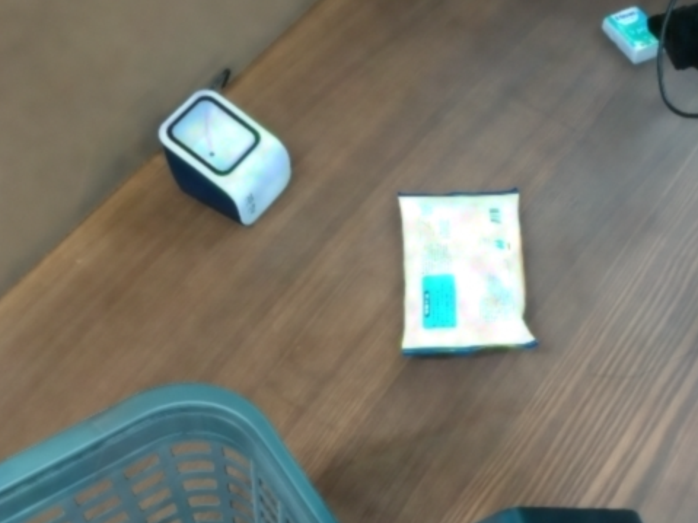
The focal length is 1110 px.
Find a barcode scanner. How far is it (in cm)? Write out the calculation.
Pixel: (239, 162)
Edge pixels: (169, 118), (273, 199)
Size in pixels = sqrt((273 - 169)^2 + (199 - 118)^2) = 132 px
Physical size: about 13.7 cm
Distance = focal length * physical size / size in pixels = 1110 * 13.7 / 132 = 115.2 cm
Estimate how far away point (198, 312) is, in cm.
112.9
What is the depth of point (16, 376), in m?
1.071
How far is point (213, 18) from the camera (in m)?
1.237
